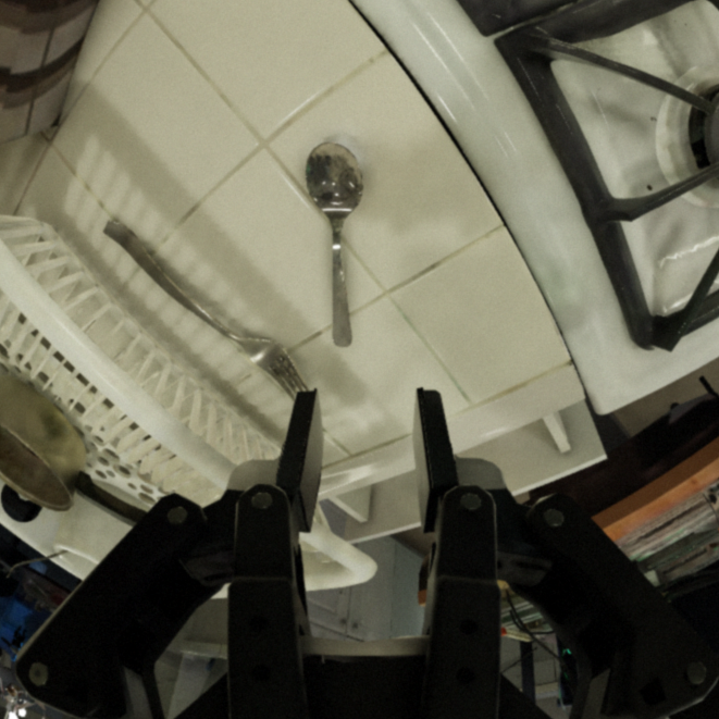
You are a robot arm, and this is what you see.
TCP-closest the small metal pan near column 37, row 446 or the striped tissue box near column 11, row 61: The striped tissue box.
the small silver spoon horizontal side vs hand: Left.
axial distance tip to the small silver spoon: 123 mm.
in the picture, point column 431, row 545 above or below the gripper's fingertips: Below.
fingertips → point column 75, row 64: 258 mm.
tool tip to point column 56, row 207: 265 mm.
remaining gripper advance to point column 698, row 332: 113 mm.
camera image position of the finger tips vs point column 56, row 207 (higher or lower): Lower.
